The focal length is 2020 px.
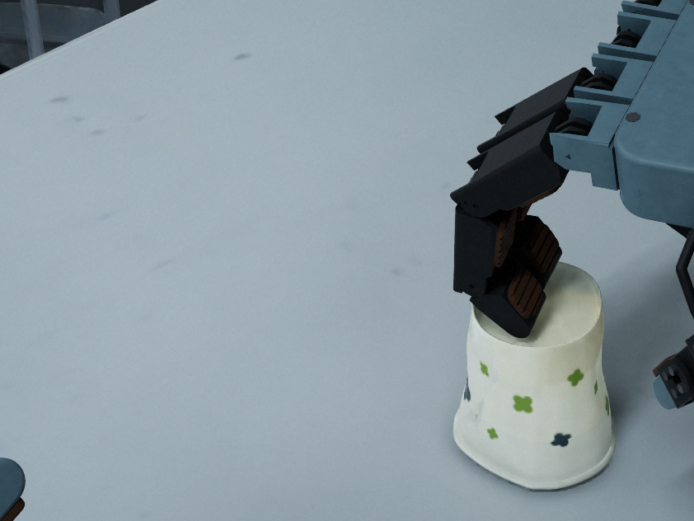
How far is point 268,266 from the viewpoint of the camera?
3.130 ft

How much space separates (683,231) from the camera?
792 millimetres

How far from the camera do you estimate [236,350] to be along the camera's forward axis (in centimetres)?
90.9

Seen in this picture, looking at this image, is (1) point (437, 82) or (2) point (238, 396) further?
(1) point (437, 82)

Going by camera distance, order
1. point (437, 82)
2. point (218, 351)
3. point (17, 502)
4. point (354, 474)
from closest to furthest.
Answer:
point (17, 502) → point (354, 474) → point (218, 351) → point (437, 82)

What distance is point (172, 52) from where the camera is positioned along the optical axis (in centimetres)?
110.1

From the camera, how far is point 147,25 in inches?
44.22

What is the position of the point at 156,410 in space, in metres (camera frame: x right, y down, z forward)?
(-0.083, 0.065, 0.881)

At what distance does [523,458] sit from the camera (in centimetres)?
82.7

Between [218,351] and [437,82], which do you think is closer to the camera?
[218,351]

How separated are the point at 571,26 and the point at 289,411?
333 millimetres

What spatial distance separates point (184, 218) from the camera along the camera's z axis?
3.233 ft

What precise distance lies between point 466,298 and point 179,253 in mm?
141

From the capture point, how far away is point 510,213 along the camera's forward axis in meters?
0.768

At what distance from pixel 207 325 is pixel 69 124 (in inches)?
7.18

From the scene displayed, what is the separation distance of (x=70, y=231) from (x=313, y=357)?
154 mm

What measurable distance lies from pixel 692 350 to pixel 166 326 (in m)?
0.299

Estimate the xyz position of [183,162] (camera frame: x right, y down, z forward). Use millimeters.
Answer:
(-83, -49, 1021)

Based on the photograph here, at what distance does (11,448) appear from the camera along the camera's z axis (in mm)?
867

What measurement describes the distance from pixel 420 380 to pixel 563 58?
264 millimetres

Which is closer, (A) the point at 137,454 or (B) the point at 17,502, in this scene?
(B) the point at 17,502

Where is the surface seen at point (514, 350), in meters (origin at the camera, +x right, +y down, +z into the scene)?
(0.066, 0.036, 0.799)

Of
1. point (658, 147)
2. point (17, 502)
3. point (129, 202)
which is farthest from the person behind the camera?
point (129, 202)
